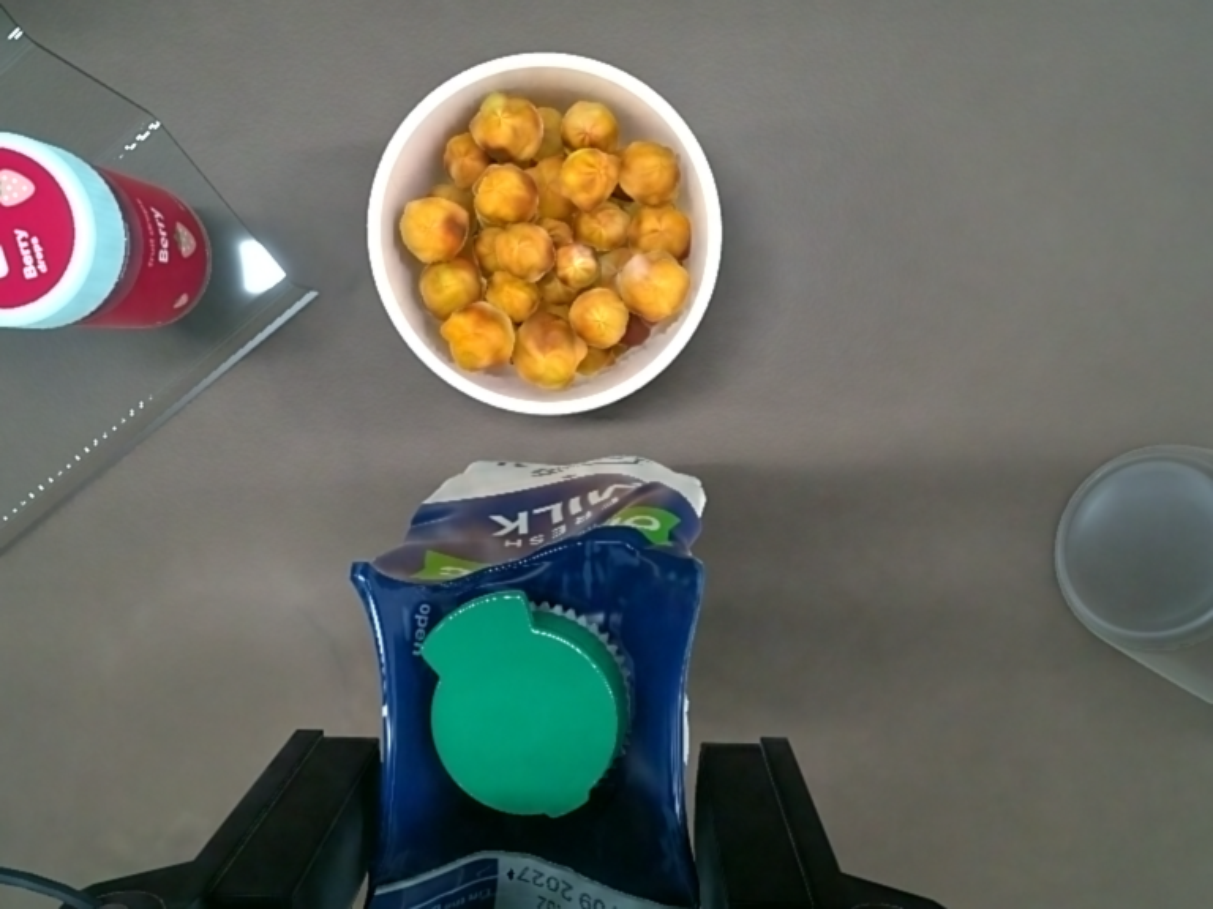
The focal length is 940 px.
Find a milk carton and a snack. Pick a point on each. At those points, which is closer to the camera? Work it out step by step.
Milk carton: at (501, 788), depth: about 14.9 cm
Snack: at (436, 232), depth: about 31.2 cm
Compare the depths: 14.9 < 31.2
Closer to the camera: milk carton
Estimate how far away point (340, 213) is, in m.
0.377
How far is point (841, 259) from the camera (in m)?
0.377
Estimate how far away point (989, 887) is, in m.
0.407
